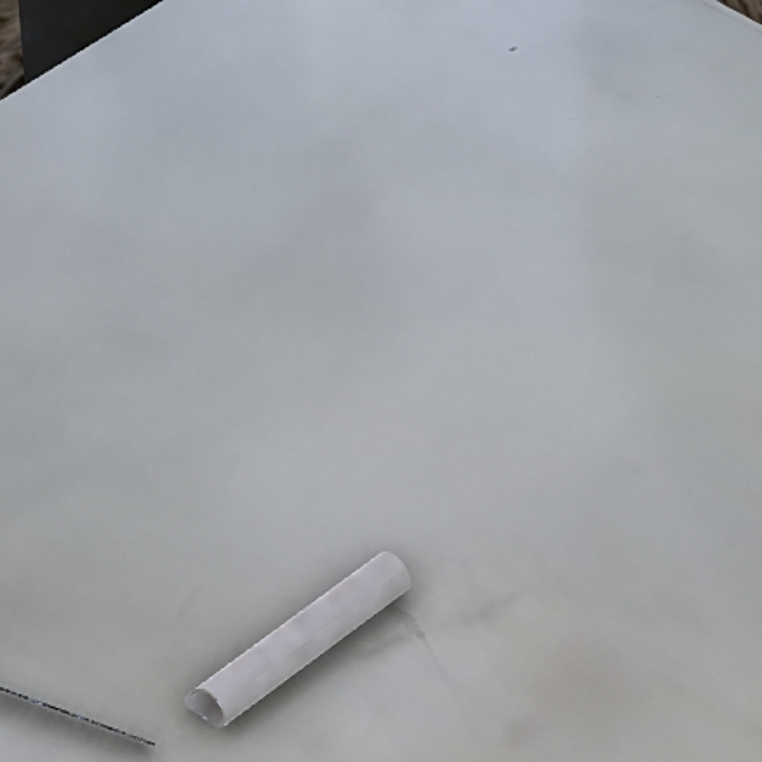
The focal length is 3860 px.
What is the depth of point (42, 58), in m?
2.10
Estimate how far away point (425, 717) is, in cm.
157.9
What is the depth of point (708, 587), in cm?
163.5
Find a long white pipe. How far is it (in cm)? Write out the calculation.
Location: (296, 646)
Endpoints: (199, 714), (403, 565)
Apparent size = √((403 - 199)² + (714 - 565)²) = 253 px
Physical size ≈ 11.0 cm
Distance = focal length · physical size / apparent size = 3860 · 11.0 / 253 = 167.8 cm
